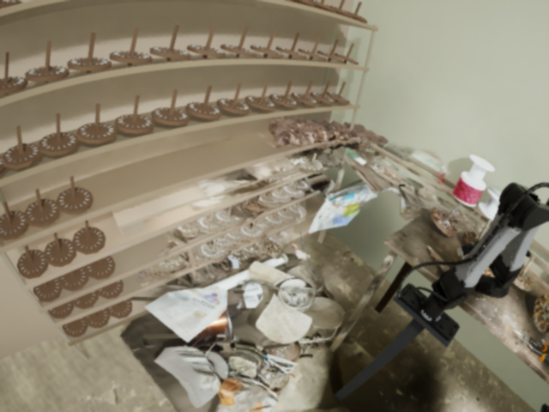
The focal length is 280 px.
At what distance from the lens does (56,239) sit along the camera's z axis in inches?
29.33

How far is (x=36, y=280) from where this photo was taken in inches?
27.85

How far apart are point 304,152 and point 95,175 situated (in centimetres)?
113.1

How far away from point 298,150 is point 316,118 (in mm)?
488

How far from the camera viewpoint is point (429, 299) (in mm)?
616

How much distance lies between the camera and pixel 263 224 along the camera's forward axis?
1.50 metres

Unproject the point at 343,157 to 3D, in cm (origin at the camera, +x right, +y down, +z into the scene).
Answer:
(39.8, -27.9, 155.1)

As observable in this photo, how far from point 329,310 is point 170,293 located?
2.366 ft

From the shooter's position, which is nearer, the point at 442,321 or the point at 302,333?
the point at 442,321

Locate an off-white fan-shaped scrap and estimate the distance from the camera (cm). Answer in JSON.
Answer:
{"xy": [289, 326], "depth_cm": 112.5}

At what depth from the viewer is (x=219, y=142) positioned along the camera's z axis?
1235 mm

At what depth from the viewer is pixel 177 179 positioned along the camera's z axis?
96.2cm

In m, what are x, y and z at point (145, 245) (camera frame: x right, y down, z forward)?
(-0.559, 0.173, 1.106)

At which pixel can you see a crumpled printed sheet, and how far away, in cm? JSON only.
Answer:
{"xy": [331, 207], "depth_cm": 150.9}

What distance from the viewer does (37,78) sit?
45.2 centimetres

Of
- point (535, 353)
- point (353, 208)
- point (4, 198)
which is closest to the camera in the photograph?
point (535, 353)

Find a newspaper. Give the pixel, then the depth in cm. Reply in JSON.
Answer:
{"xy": [171, 310], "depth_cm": 98.6}

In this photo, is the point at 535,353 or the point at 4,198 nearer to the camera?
the point at 535,353

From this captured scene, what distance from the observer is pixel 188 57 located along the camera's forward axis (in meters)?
0.71

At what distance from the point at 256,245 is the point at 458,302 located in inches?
46.34
